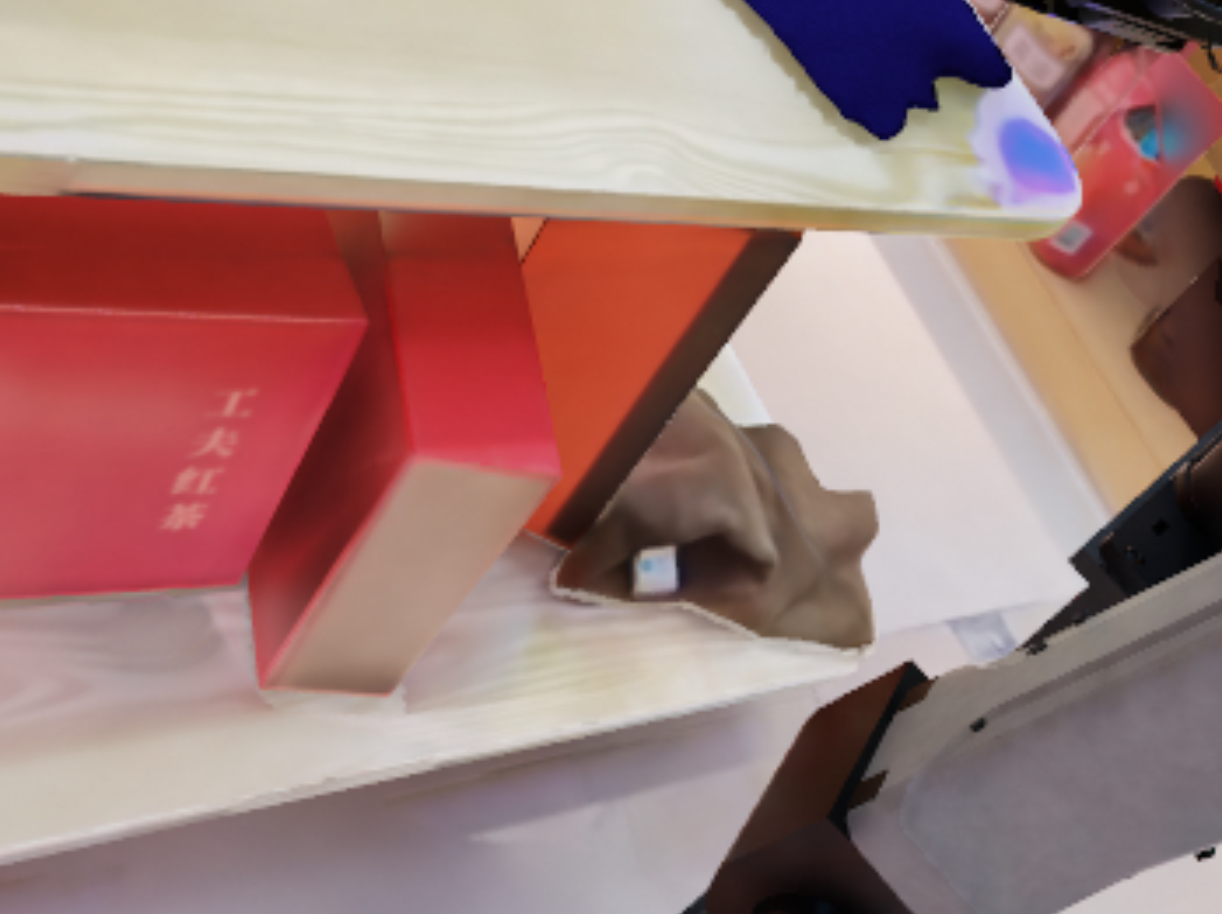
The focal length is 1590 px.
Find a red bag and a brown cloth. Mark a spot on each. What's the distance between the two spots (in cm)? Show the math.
Red bag: at (1136, 141), depth: about 147.4 cm
Brown cloth: at (740, 558), depth: about 99.5 cm
Difference across the image: about 53.6 cm
Depth difference = 147.4 - 99.5 = 47.9 cm
Distance = sqrt(difference across the image^2 + depth difference^2) = sqrt(53.6^2 + 47.9^2) = 71.9 cm
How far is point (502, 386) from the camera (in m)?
0.713
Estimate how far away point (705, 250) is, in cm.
79.8
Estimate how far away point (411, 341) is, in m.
0.698
